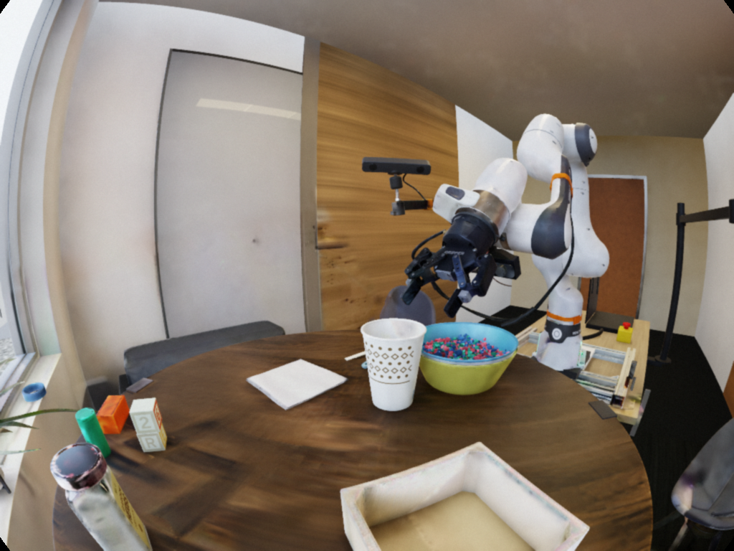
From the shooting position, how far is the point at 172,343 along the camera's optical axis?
134.4 centimetres

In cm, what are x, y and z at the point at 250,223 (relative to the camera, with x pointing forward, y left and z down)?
(176.8, 70.3, -31.4)

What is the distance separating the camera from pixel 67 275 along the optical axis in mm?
1058

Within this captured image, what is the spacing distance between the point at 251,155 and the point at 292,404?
169.7 centimetres

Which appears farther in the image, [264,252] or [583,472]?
[264,252]

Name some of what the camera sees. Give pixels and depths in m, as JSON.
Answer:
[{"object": "white napkin", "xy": [292, 383], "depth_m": 0.473}, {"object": "green cylinder block", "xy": [92, 425], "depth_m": 0.226}, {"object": "white cup", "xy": [396, 361], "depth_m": 0.378}, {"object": "yellow green bowl", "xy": [452, 381], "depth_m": 0.411}, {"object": "white toy blocks", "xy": [143, 419], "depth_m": 0.263}]

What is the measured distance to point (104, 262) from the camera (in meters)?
1.203

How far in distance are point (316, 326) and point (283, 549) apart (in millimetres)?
2037

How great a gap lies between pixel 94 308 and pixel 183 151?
97.6 cm

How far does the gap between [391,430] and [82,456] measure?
334 millimetres

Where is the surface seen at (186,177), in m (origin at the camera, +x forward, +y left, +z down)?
(1.457, 0.995, -0.540)

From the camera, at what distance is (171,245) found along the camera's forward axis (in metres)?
1.453

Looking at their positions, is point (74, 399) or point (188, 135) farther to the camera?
point (188, 135)

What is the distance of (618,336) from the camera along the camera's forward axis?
1.018 meters

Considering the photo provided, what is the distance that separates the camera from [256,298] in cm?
185.0

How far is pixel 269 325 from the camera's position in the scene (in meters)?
1.711

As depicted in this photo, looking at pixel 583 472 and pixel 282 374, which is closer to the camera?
pixel 583 472

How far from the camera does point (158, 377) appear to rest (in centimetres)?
45.6
